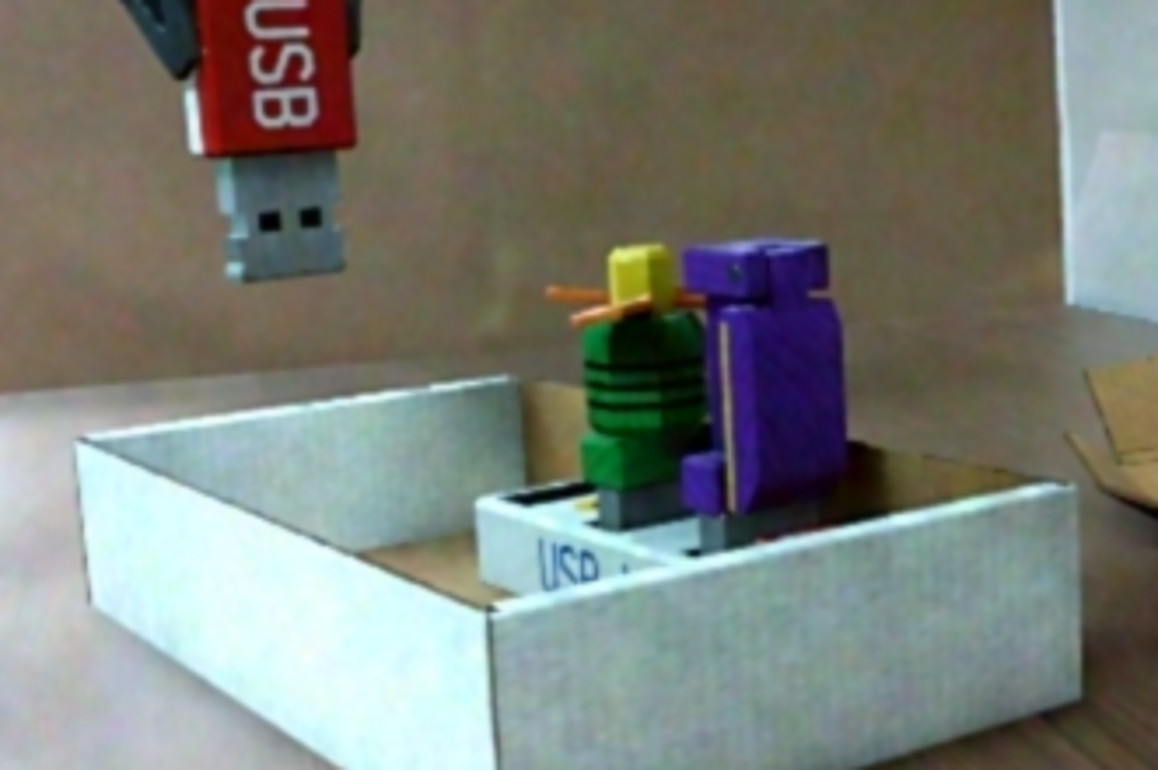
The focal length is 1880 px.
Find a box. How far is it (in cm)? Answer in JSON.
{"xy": [488, 729], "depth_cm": 39.8}
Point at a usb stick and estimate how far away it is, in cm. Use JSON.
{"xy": [264, 12], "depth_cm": 55.6}
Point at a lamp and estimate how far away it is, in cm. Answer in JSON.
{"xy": [760, 327], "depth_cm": 51.7}
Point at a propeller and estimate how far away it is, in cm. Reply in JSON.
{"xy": [638, 274], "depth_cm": 57.4}
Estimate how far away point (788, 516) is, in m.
0.547
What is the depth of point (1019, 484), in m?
0.504
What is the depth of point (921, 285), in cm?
134.3
